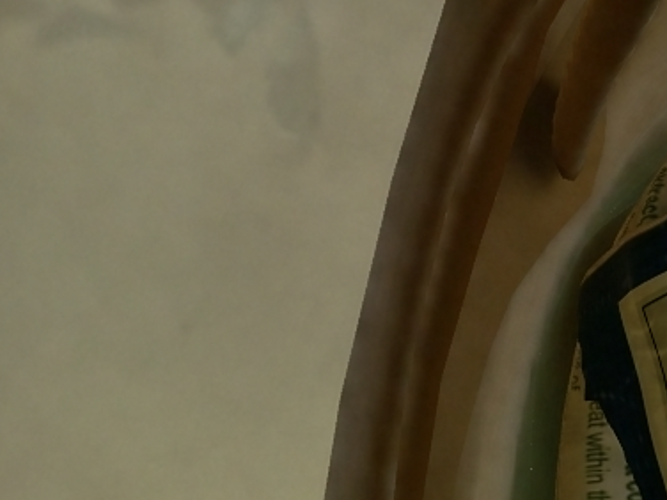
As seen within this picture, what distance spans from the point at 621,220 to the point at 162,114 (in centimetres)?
11.2

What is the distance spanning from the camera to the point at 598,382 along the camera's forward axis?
0.202 metres

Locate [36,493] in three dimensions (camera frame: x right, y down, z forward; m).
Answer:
(-0.066, 0.054, 0.326)

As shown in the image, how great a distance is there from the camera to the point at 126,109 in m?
0.348

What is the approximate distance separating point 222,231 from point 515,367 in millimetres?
180

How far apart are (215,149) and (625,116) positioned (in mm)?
202

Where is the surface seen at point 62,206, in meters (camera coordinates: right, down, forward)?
(-0.063, -0.010, 0.342)

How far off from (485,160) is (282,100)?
11.93 inches

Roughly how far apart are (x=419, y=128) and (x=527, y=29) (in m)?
0.014

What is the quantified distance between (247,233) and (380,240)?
12.01 inches

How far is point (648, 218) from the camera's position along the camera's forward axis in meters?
0.206

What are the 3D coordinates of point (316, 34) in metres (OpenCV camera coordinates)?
(-0.004, -0.053, 0.353)

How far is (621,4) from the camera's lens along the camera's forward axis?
2.36 inches

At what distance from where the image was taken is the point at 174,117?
34.7cm

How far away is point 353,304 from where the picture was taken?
33.7cm

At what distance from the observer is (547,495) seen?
0.930ft

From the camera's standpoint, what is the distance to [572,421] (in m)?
0.205

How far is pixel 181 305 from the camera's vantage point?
33.6 cm
